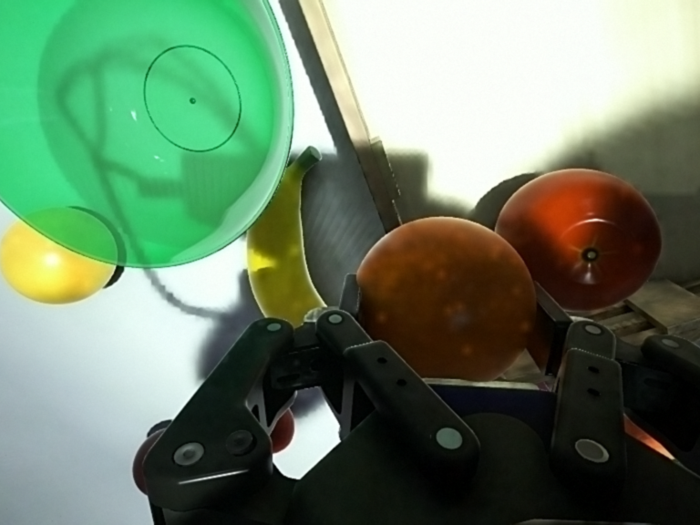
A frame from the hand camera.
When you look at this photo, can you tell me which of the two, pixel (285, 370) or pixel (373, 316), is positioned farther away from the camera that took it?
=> pixel (373, 316)
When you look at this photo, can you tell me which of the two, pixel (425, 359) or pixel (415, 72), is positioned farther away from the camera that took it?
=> pixel (415, 72)
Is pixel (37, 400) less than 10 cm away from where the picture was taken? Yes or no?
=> No
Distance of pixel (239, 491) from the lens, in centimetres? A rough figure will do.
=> 7
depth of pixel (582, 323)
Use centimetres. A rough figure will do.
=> 12
